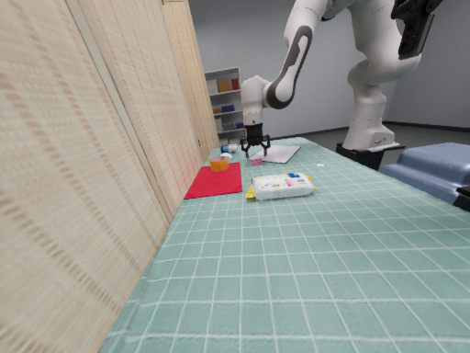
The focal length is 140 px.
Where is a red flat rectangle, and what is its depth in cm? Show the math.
Pixel: (210, 181)
Edges: (191, 183), (241, 176)
Span in pixels = sqrt((241 - 191)^2 + (183 - 176)^2) = 50 px
Actual span: about 22.6 cm
Distance = focal length * actual span / span in pixels = 140 * 22.6 / 50 = 63.3 cm
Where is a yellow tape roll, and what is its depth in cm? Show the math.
Pixel: (216, 165)
Edges: (210, 165), (227, 161)
Span in pixels = sqrt((227 - 210)^2 + (165 - 161)^2) = 17 px
Actual span: about 8.8 cm
Distance = focal length * actual span / span in pixels = 140 * 8.8 / 17 = 72.5 cm
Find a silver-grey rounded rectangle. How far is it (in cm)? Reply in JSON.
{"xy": [289, 151], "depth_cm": 83.7}
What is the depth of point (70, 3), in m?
0.245
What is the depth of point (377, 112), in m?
0.621
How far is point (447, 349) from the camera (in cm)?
16.2
